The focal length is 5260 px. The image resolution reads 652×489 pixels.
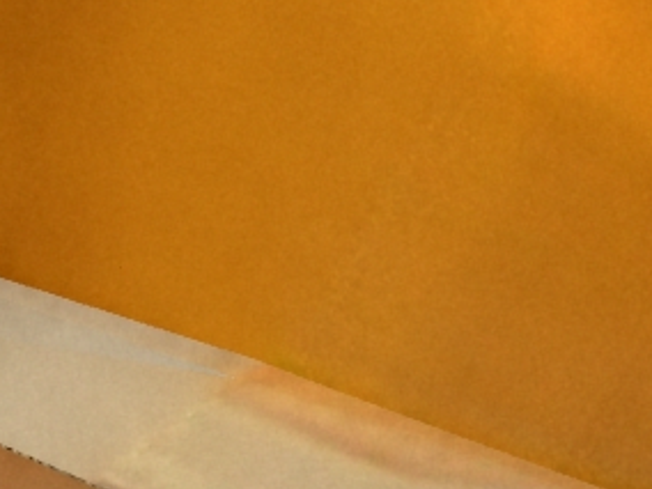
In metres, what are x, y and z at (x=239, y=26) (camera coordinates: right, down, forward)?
(-0.009, -0.022, 0.540)

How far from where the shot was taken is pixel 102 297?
55.7 cm

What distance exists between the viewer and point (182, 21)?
1.785ft

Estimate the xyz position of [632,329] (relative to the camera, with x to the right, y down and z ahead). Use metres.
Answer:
(0.030, 0.008, 0.521)

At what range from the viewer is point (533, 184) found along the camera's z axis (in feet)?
1.72

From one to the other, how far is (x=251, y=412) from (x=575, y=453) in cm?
3.6

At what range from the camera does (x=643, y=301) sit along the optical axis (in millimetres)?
519

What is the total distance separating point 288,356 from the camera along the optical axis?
545 millimetres

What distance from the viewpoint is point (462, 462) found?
1.740 feet

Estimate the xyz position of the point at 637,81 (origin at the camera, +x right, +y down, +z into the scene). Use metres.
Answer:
(0.030, -0.016, 0.514)

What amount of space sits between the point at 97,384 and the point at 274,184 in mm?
29

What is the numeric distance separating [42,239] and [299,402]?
0.04m

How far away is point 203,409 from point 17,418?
0.02 metres

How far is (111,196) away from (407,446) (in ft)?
0.15

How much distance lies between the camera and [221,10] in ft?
1.77

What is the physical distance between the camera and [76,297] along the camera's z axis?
1.835 feet

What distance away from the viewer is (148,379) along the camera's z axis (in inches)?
21.54
